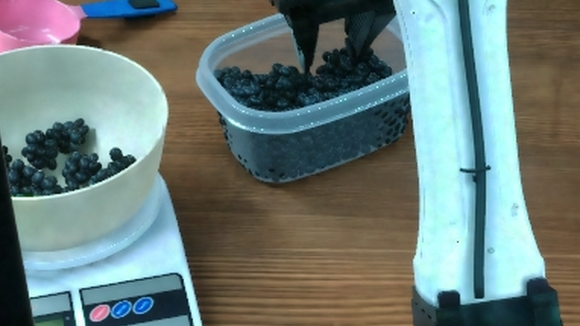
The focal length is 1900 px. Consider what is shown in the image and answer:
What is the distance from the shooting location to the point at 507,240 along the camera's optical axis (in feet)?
3.255

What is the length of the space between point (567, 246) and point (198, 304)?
258 millimetres

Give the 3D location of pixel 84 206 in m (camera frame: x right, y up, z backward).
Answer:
(-0.132, -0.028, -1.223)

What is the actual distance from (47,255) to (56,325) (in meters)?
0.051

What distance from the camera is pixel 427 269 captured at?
1.003 meters

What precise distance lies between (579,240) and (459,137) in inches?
14.05

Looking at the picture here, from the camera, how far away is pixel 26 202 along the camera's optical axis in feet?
3.963

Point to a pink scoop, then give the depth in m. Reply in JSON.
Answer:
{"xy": [58, 26], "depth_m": 1.514}

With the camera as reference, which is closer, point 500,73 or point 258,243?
point 500,73

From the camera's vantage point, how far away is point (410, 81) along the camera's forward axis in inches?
39.82

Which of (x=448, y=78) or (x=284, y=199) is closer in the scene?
(x=448, y=78)

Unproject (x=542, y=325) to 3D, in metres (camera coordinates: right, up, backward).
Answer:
(0.133, -0.086, -0.999)

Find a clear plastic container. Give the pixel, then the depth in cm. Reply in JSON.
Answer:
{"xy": [249, 46], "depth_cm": 139.6}

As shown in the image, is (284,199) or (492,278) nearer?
(492,278)

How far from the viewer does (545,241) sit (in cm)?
131.2

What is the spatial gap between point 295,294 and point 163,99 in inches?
6.27

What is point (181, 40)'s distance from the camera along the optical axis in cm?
151.4

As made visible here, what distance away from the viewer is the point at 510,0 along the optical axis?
1.540 m

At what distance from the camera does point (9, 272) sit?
0.955 m
